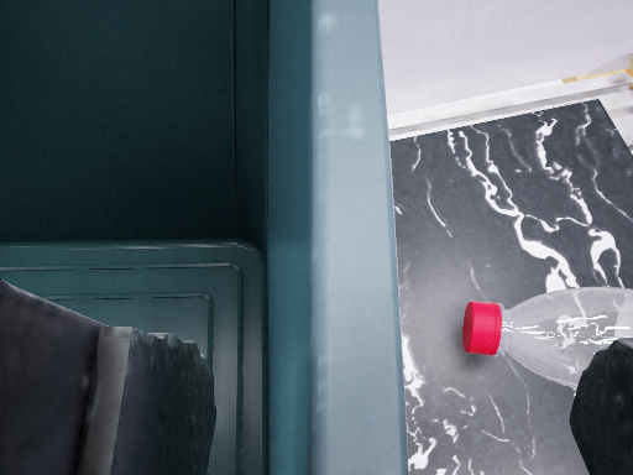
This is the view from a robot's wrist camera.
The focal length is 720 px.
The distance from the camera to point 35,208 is 0.452 m.
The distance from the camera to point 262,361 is 0.451 m.
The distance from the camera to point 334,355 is 0.085 m.
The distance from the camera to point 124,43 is 0.342 m.
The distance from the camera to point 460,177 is 0.529 m.
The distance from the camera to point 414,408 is 0.441 m.
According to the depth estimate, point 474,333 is 0.420 m from the camera.
